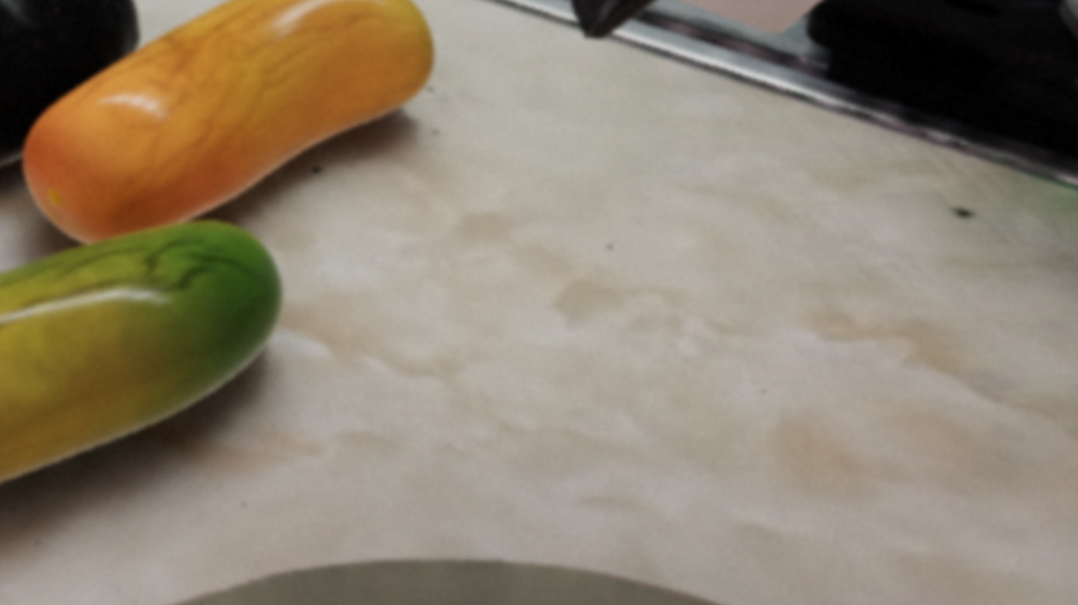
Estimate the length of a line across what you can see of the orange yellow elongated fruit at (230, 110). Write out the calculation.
Physical size ≈ 4.6 cm
Edge pixels: (183, 23), (265, 174)
Size in pixels = √((265 − 183)² + (174 − 23)²) = 172 px
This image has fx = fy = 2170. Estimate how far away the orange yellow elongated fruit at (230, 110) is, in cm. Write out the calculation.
Distance from the camera = focal length × physical size / size in pixels = 2170 × 4.6 / 172 = 58.0 cm
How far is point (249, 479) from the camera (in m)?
0.495
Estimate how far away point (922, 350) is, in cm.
53.7
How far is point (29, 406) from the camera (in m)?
0.471
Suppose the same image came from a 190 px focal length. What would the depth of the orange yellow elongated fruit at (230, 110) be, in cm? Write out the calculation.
Distance from the camera = focal length × physical size / size in pixels = 190 × 4.6 / 172 = 5.1 cm
